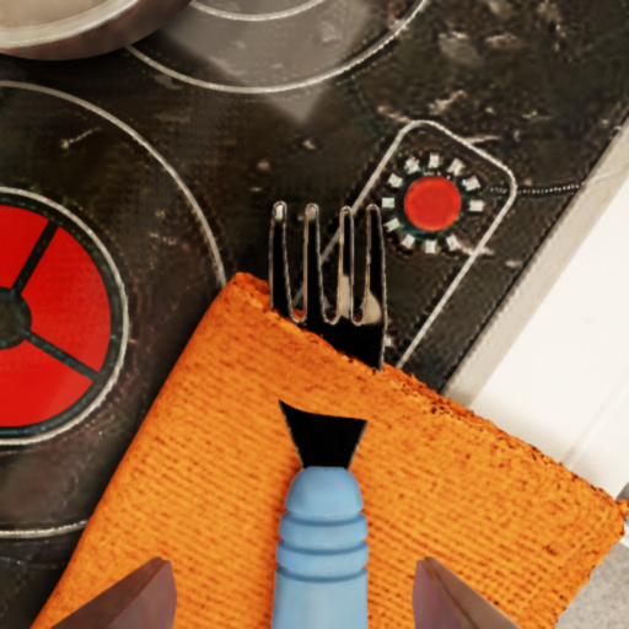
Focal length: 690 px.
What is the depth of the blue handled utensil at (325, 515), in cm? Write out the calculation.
True span: about 1.8 cm
Edges: (282, 514), (365, 516)
Span in the image = sqrt((365 - 282)^2 + (516 - 514)^2) = 83 px
Depth = focal length * true span / span in the image = 690 * 1.8 / 83 = 15.0 cm
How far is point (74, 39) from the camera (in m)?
0.137
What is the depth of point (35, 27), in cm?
12.6
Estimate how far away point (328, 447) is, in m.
0.150
